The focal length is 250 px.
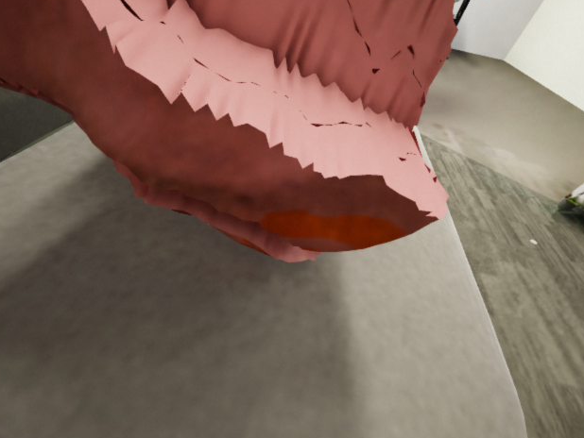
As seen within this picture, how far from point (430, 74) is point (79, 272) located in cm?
20.9

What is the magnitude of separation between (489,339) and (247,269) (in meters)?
0.165

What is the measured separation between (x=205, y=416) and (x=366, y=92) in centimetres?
15.6

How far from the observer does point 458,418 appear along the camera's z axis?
0.408ft

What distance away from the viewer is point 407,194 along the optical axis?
8.9 centimetres

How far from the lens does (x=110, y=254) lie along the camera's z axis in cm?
14.5

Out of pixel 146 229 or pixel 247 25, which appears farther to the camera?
pixel 146 229

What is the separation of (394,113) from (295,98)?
0.063 meters

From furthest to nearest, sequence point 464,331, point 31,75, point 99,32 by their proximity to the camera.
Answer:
point 464,331 → point 31,75 → point 99,32

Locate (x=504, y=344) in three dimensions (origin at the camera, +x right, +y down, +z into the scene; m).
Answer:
(0.649, 0.381, 0.764)

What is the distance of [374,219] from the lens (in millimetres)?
104

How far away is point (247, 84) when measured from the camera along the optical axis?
0.079 metres

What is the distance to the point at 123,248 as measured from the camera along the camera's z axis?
149 millimetres

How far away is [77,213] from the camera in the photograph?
0.163m

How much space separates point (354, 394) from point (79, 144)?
10.58 inches

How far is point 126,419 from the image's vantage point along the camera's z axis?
9.7cm

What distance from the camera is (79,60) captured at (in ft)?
0.263

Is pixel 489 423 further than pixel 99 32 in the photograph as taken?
Yes

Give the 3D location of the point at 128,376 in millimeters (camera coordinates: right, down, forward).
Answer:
(-68, 65, 106)

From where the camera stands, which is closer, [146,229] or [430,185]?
[430,185]

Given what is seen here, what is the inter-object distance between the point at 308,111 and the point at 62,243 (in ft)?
0.518

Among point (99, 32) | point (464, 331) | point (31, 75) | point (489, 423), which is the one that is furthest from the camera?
point (464, 331)

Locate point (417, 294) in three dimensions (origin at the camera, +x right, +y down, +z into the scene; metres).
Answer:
(0.085, 0.051, 0.170)
